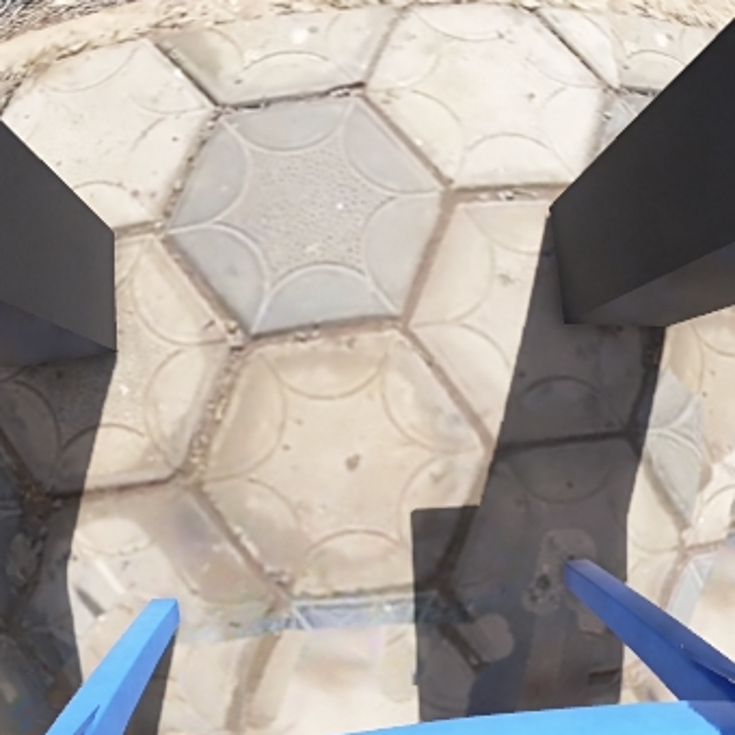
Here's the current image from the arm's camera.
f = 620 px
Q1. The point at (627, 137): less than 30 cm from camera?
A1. No

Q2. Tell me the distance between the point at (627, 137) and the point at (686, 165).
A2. 9.3 cm

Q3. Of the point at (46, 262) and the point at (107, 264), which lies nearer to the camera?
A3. The point at (46, 262)

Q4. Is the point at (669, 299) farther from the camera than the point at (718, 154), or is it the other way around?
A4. The point at (669, 299)

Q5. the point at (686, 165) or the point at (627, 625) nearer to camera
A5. The point at (686, 165)

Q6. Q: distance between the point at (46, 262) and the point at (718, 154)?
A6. 49.3 cm

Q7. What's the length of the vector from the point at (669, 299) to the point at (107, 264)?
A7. 54.7 cm

